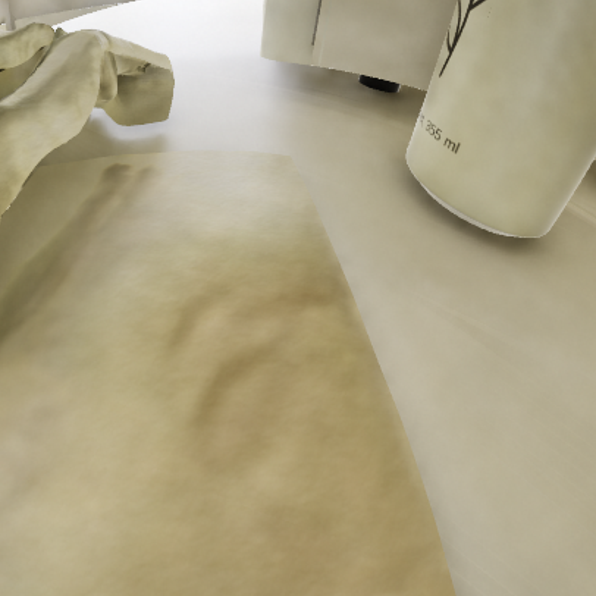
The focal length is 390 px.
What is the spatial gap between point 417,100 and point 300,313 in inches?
7.09

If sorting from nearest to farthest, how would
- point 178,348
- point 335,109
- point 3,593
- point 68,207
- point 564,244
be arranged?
1. point 3,593
2. point 178,348
3. point 68,207
4. point 564,244
5. point 335,109

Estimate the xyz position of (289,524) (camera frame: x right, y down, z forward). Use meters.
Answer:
(-0.001, 0.033, 0.050)

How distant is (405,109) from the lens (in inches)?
7.07

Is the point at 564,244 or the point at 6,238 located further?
the point at 564,244

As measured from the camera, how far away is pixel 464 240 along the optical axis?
107 mm

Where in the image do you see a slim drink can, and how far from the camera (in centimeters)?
[548, 65], 6.9 centimeters

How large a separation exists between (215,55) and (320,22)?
0.110 m

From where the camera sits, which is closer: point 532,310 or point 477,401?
point 477,401

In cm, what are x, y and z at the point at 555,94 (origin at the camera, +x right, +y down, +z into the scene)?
(6.2, -5.2, 7.3)

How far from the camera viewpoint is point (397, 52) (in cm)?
13.6

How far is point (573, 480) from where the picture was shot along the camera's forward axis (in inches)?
2.38

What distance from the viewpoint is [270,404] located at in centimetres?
6.2

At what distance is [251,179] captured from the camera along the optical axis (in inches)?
4.21

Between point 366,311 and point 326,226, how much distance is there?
0.029m

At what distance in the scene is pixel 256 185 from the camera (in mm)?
105

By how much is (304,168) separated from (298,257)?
1.77 inches

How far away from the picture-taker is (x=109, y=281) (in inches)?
2.90
